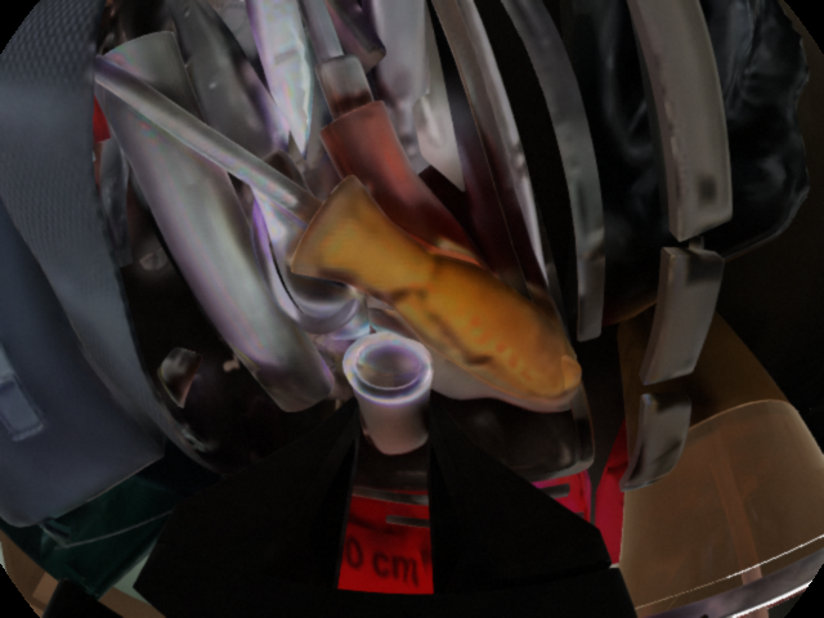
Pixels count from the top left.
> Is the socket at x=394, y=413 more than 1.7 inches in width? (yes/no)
no
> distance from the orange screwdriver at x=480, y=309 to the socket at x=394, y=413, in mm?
approx. 48 millimeters
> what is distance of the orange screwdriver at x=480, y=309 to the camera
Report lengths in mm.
approx. 72 millimeters
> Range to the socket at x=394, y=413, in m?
approx. 0.101 meters
